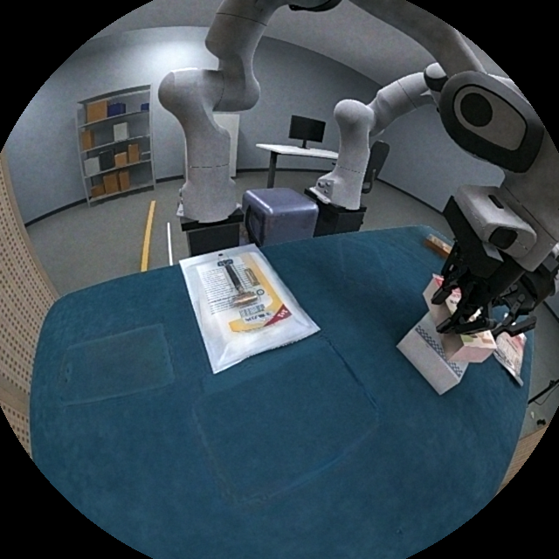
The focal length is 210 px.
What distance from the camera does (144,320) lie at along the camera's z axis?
0.28 metres

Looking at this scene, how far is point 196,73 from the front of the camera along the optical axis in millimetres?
257

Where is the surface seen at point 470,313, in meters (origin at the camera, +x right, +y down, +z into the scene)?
(0.252, 0.044, 0.196)

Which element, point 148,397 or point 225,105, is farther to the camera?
point 225,105

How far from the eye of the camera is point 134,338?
10.01 inches

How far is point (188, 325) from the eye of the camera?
0.953 ft

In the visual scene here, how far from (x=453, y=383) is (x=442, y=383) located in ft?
0.07

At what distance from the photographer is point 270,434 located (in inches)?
7.59

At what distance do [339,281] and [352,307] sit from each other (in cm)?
7.0

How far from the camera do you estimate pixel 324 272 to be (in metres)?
0.43

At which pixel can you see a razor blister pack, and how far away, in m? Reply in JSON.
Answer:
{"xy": [238, 296], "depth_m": 0.318}

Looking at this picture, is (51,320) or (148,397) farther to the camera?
(51,320)

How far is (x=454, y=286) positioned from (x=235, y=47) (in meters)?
0.57

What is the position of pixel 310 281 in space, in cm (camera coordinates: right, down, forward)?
(5.9, 0.4, 40.0)

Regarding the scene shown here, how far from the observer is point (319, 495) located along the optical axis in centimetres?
13.8

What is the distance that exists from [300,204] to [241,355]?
507mm

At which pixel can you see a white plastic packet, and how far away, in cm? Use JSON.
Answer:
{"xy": [211, 301], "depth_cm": 32.2}

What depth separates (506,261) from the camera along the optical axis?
0.396 feet

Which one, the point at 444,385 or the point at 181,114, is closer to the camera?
the point at 444,385
